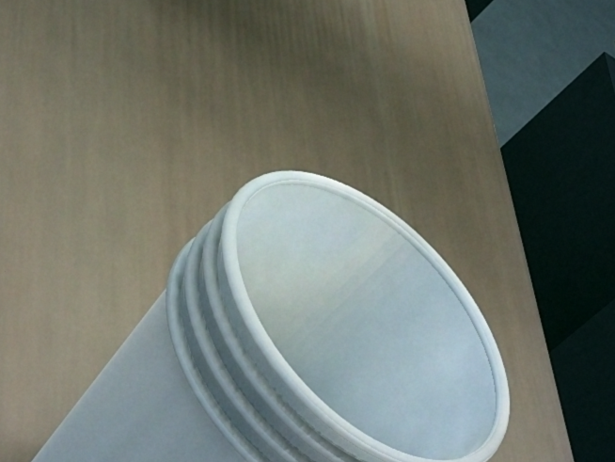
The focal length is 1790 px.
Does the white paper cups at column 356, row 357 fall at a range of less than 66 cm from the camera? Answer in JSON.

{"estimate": true}

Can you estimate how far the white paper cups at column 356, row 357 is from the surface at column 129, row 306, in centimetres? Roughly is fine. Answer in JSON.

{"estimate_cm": 10}

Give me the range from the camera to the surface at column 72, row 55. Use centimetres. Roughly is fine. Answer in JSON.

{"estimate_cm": 53}

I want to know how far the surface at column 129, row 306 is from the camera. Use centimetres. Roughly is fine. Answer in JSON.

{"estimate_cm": 48}

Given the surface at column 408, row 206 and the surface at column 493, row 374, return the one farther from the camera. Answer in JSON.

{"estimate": "surface at column 408, row 206"}

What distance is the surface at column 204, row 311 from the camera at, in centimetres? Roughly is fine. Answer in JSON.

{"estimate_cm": 35}

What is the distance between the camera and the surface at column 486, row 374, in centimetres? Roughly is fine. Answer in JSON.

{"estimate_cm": 38}

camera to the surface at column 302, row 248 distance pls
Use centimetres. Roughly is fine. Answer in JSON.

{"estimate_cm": 39}

